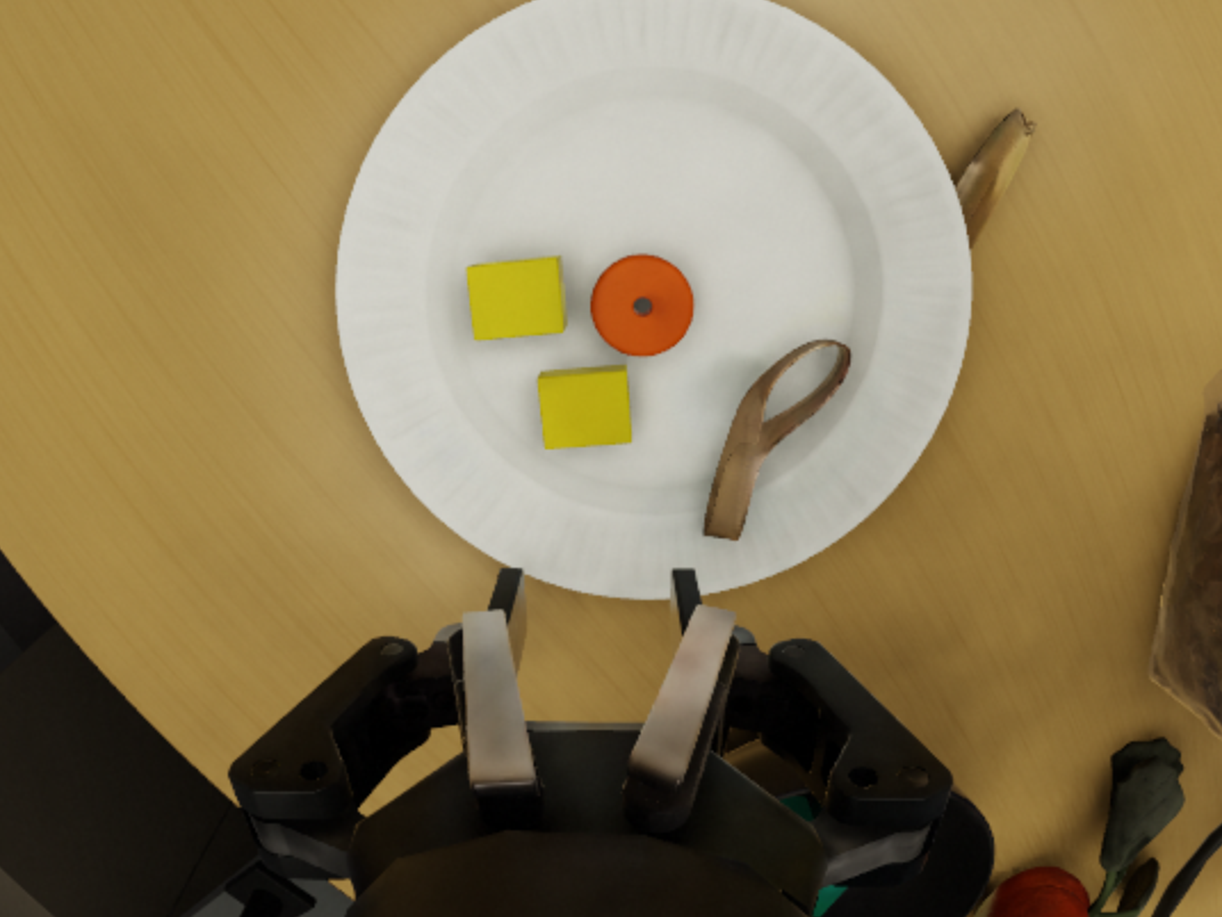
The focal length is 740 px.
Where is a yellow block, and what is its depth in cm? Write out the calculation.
Position in the image: (603, 411)
Edge pixels: (540, 410), (629, 403)
Size in pixels = √((629 − 540)² + (410 − 403)²) = 89 px
Actual size ≈ 3.2 cm
Depth = focal length × actual size ÷ size in pixels = 740 × 3.2 ÷ 89 = 26.6 cm
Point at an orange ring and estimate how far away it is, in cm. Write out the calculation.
Position in the image: (625, 281)
Edge pixels: (591, 304), (695, 304)
Size in pixels = 695 − 591 = 104 px
Actual size ≈ 3.6 cm
Depth = focal length × actual size ÷ size in pixels = 740 × 3.6 ÷ 104 = 25.6 cm
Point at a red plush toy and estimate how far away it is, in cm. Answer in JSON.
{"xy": [1045, 909], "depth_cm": 32.9}
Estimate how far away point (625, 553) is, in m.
0.28
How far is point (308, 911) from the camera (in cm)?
54.7
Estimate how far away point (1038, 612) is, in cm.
30.7
